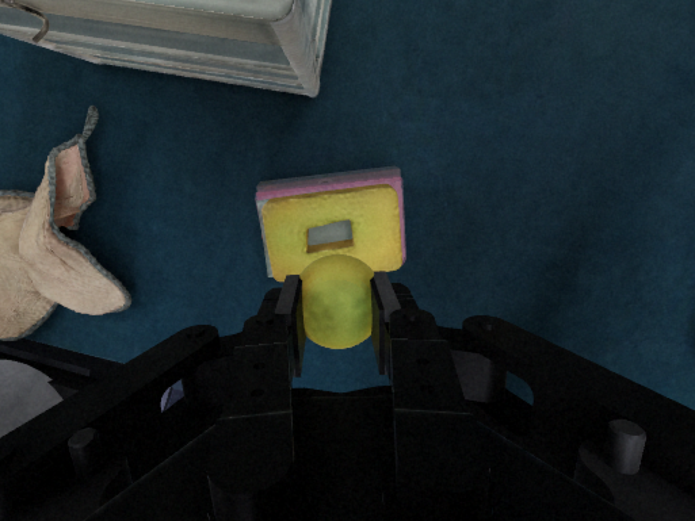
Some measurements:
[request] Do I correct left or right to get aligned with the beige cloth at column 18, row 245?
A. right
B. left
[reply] B. left
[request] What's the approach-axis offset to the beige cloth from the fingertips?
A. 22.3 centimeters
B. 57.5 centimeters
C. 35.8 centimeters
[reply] A. 22.3 centimeters
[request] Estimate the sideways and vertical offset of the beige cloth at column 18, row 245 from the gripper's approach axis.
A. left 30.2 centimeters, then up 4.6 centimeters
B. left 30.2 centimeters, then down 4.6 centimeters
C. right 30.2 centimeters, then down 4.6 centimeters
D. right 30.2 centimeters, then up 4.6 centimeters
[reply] B. left 30.2 centimeters, then down 4.6 centimeters
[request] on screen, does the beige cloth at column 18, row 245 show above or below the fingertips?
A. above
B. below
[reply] A. above
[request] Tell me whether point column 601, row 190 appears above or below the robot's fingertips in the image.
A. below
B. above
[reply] B. above
